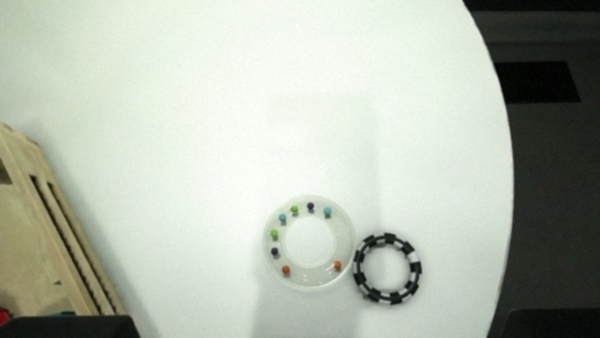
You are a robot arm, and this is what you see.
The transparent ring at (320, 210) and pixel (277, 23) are 9 in apart.
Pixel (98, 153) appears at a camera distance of 13 in.
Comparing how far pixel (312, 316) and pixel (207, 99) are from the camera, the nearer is pixel (312, 316).
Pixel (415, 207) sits 13 in from the camera.
